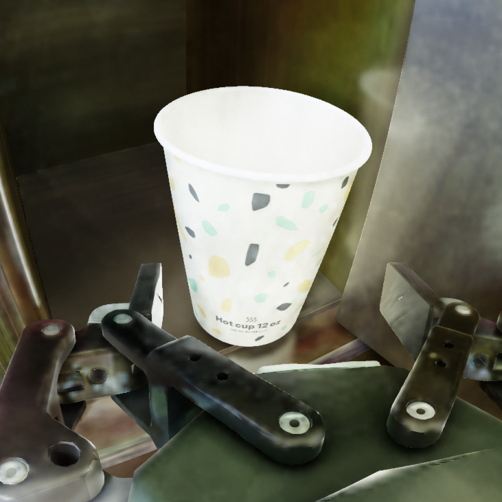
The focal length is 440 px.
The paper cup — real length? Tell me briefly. I'd guess 4.4 inches.
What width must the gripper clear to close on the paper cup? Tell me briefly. It measures about 2.9 inches.
